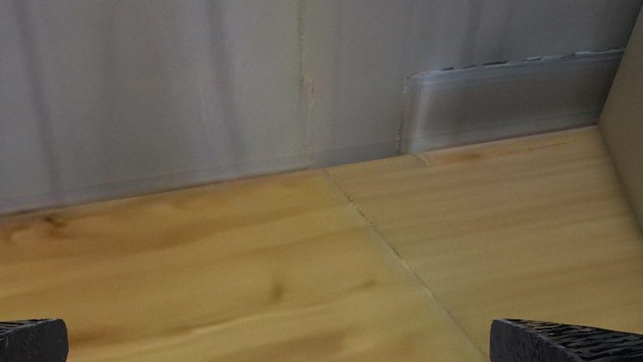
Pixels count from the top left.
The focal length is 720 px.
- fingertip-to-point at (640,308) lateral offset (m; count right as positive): +0.203
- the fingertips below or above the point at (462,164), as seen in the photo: below
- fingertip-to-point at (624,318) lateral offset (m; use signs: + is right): +0.191
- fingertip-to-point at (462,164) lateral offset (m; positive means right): +0.112
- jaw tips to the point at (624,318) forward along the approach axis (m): 0.246
